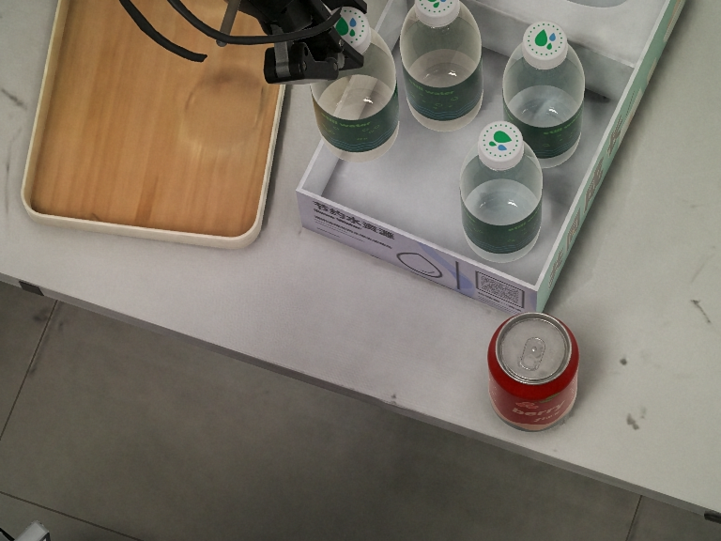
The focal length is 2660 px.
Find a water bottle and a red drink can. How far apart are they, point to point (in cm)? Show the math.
Water bottle: pixel (438, 82), depth ≈ 196.8 cm
Red drink can: pixel (539, 393), depth ≈ 189.4 cm
Offset in the image plane ≈ 23.7 cm
Depth offset = 196.8 - 189.4 = 7.4 cm
Distance = √(offset in the image plane² + depth offset²) = √(23.7² + 7.4²) = 24.8 cm
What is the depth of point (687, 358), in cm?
200.5
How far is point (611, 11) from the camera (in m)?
2.02
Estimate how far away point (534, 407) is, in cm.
191.9
